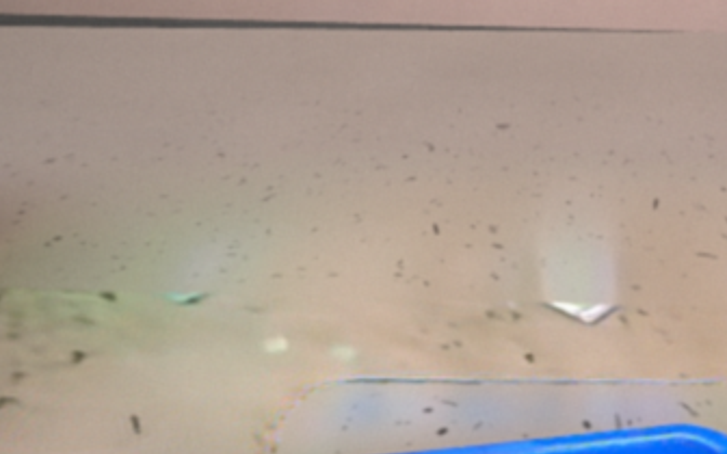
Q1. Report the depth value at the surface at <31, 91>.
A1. 29.3 in.

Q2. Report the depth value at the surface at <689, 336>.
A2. 14.5 in.

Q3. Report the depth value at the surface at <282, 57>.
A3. 31.3 in.

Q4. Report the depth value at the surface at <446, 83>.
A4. 27.9 in.

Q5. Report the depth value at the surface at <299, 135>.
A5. 24.6 in.

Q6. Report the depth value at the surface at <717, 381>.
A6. 13.2 in.

